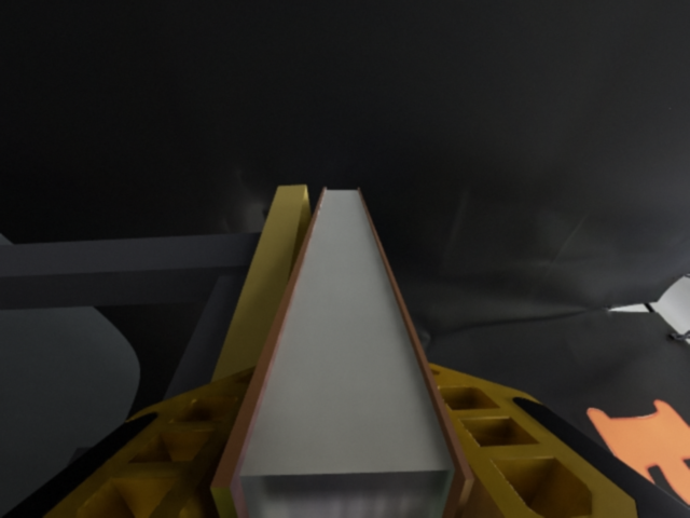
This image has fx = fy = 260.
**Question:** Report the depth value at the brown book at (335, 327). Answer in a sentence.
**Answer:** It's roughly 71 millimeters from the lens.

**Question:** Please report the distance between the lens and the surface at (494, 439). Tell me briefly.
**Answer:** Looks like 58 millimeters.

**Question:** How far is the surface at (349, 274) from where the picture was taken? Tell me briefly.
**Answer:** Close to 100 millimeters.

